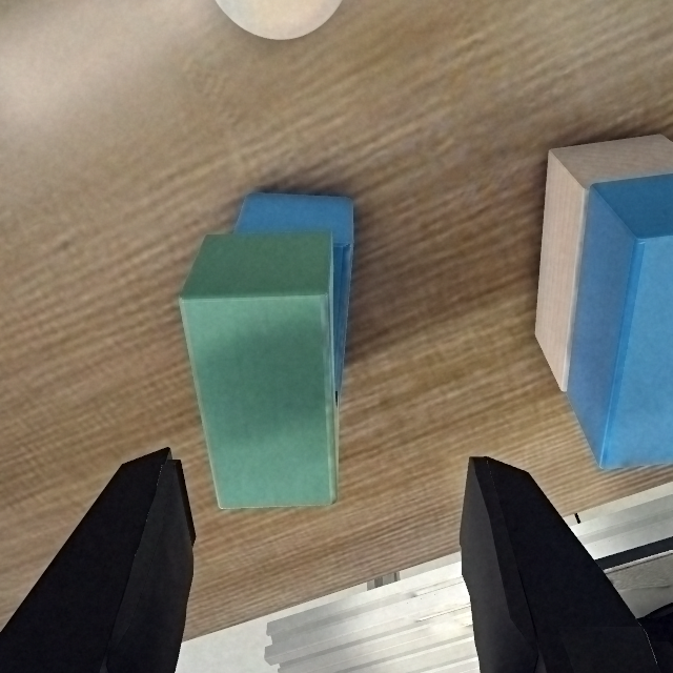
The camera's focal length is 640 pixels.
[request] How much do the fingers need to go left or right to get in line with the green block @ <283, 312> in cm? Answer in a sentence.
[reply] The TCP must translate sideways to align with the green block @ <283, 312>, by 0.9 centimeters to the left.
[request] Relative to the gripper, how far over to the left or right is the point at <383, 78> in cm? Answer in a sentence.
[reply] In the left-right direction, the point at <383, 78> is displaced from the claw by 1.3 centimeters to the right.
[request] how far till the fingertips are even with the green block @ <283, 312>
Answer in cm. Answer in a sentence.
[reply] Projected onto the approach axis, the distance from the fingertips to the green block @ <283, 312> comes to 2.3 centimeters.
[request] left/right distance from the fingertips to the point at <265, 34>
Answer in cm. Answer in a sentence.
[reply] With respect to the gripper tips, the lateral displacement of the point at <265, 34> is 1.3 centimeters to the left.
